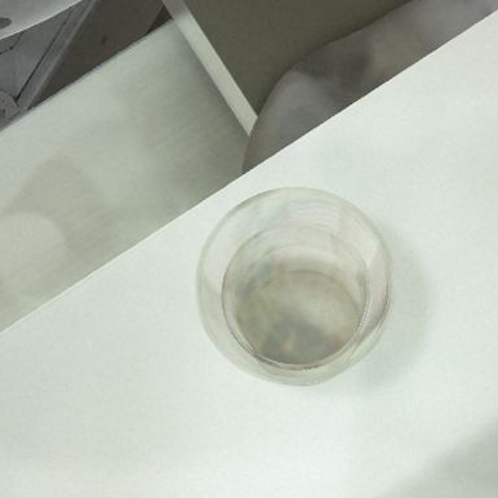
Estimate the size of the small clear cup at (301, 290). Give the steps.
Real span ≈ 5.6 cm
Opposite edges: (243, 348), (350, 242)
Span in the image = √((350 - 243)² + (348 - 242)²) = 151 px
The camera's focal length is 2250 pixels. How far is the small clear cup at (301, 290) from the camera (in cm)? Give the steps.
Depth = focal length × real span / span in the image = 2250 × 5.6 / 151 = 83.4 cm
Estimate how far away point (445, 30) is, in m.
1.08
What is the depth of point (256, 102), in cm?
109.8
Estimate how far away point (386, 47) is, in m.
1.08
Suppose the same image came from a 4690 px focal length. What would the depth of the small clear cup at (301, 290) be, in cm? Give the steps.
Depth = focal length × real span / span in the image = 4690 × 5.6 / 151 = 173.9 cm
